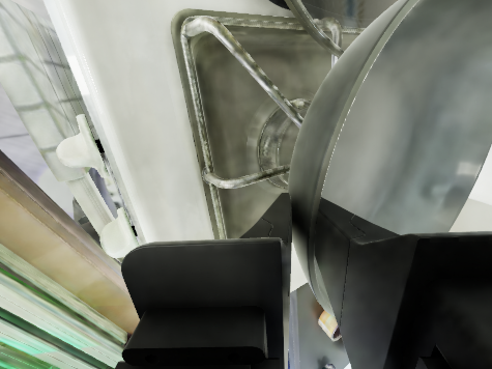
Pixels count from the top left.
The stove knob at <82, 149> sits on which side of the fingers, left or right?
left
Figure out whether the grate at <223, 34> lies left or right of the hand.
left
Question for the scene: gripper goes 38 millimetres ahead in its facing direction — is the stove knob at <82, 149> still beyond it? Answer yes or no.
Yes
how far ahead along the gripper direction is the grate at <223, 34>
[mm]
38
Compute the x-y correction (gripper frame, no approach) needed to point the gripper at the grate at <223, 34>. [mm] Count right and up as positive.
(-38, 82)
